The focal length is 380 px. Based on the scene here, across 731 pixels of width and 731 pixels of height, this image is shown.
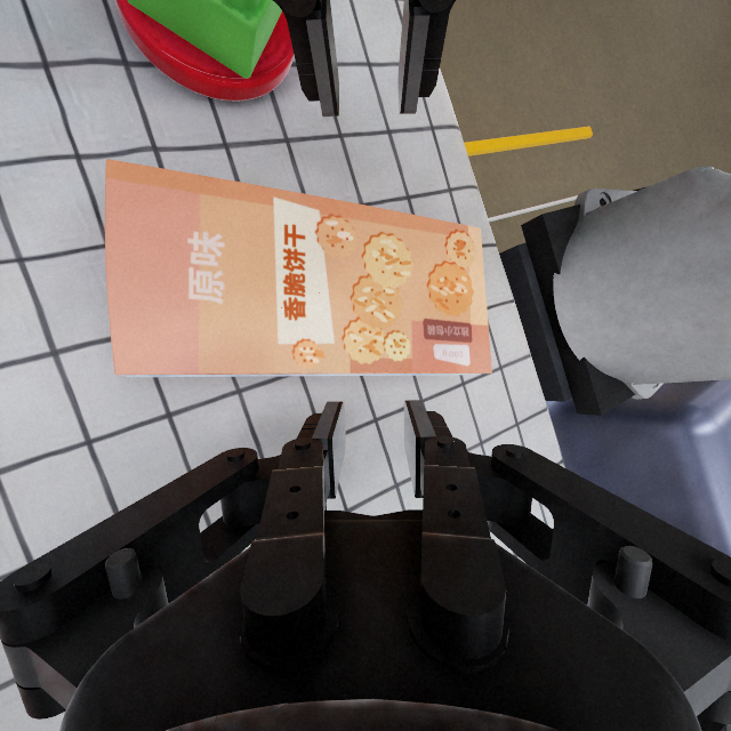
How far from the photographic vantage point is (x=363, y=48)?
264mm

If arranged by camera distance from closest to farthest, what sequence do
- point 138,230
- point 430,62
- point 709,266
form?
point 430,62 < point 138,230 < point 709,266

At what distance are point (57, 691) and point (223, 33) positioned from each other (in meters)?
0.257

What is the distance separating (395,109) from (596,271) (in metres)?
0.189

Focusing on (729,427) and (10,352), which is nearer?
(10,352)

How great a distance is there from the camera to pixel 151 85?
0.211 metres

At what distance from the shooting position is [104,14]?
0.668ft

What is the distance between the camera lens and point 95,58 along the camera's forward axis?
0.201 meters

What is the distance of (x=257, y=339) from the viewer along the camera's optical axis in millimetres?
182

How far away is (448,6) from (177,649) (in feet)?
0.572

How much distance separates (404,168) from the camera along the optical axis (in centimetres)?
27.2

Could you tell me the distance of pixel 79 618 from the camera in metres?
0.067

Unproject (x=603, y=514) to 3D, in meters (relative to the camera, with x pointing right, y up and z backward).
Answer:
(0.050, -0.031, -0.079)

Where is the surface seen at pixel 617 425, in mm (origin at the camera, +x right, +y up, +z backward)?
(288, -69, -429)

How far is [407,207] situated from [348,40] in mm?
119

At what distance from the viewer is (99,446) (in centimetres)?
19.3

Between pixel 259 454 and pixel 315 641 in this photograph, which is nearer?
pixel 315 641
